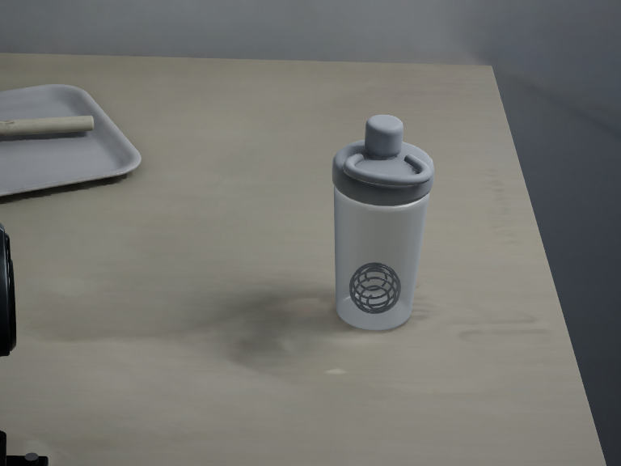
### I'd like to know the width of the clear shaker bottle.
Roughly 0.07m.

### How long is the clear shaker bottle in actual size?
Roughly 0.16m.

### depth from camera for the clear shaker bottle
Roughly 1.38m.

